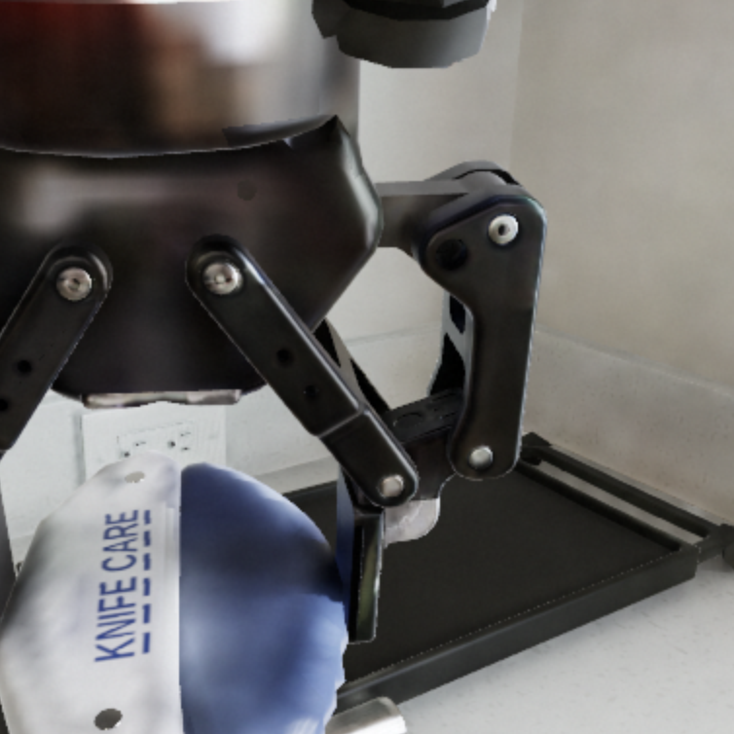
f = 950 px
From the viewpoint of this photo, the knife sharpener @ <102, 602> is 20.2 cm away.
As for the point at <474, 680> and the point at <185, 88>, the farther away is the point at <474, 680>.
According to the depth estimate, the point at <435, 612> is 57.9 cm from the camera.
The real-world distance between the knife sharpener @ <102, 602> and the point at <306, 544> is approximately 4.9 cm.
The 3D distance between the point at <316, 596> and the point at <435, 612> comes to 39.0 cm.
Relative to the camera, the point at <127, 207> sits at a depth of 16.2 cm.
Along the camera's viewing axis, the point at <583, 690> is 55.1 cm out.
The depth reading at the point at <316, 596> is 20.6 cm.
